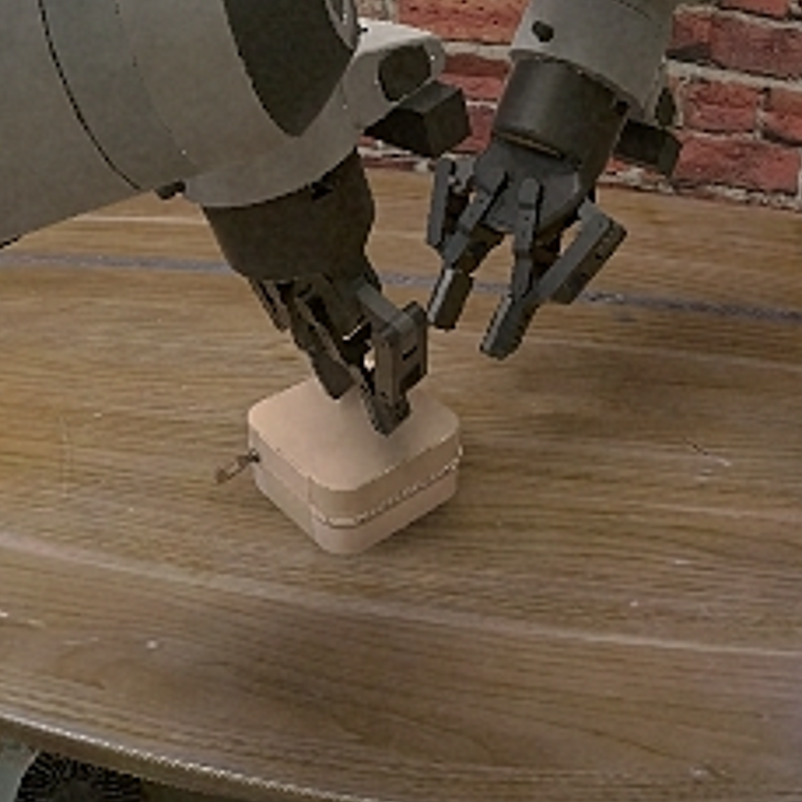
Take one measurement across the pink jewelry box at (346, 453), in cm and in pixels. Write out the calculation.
Actual span: about 11.7 cm
Edge pixels: (262, 400), (432, 507)
Span in pixels = sqrt((432 - 262)^2 + (507 - 400)^2) = 201 px
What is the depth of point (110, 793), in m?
1.098
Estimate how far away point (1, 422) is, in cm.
55.7
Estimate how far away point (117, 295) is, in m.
0.703
